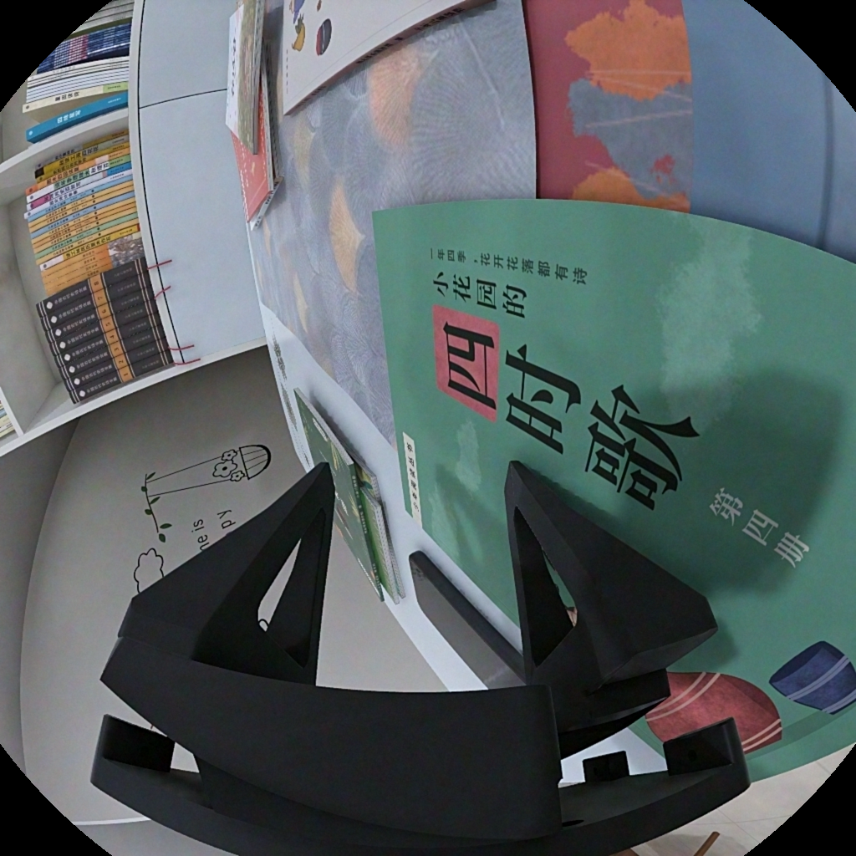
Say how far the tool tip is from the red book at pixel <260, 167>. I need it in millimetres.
It measures 335 millimetres.

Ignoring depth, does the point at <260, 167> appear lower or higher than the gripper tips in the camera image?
In the camera image, the point at <260, 167> appears higher than the gripper tips.

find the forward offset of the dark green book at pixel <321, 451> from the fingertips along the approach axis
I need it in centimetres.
Close to 21.5 centimetres.

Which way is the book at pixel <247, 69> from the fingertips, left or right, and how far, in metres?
About 0.160 metres to the left.

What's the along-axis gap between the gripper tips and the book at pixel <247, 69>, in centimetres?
Something like 26.8 centimetres.

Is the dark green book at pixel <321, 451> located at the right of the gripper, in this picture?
No.

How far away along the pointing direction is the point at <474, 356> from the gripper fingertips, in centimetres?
1.9 centimetres in the pointing direction.

